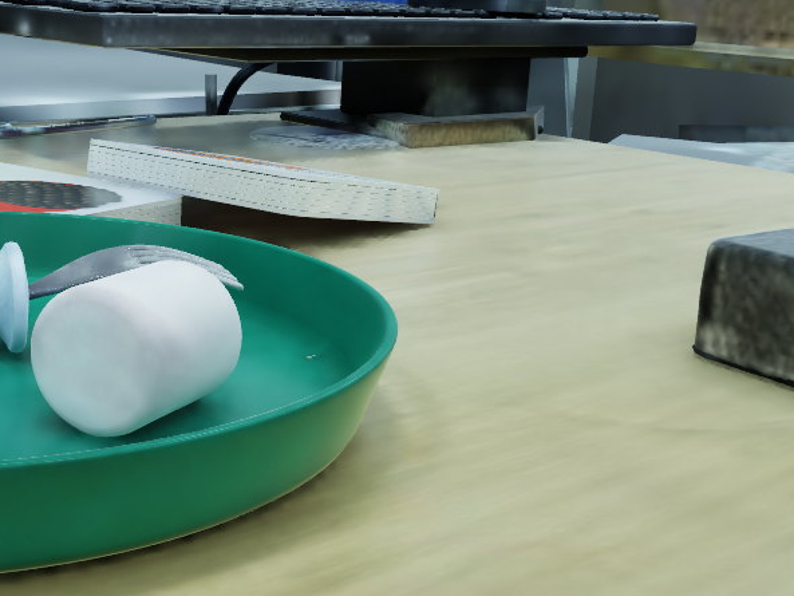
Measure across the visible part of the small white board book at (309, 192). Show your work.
Real span ≈ 12.7 cm
Endpoints: (88, 157), (434, 213)
Apparent span = √((434 - 88)² + (213 - 157)²) = 351 px
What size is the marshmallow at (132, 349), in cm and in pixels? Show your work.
Real span ≈ 4.0 cm
Endpoints: (36, 381), (238, 314)
Apparent span = √((238 - 36)² + (381 - 314)²) = 213 px
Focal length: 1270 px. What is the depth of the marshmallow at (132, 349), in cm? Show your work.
Distance from the camera = focal length × real span / apparent span = 1270 × 4.0 / 213 = 23.8 cm
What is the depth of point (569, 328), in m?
0.339
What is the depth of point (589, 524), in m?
0.217
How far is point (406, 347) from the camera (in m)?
0.315
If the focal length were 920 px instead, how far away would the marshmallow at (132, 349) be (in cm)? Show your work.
Distance from the camera = focal length × real span / apparent span = 920 × 4.0 / 213 = 17.3 cm
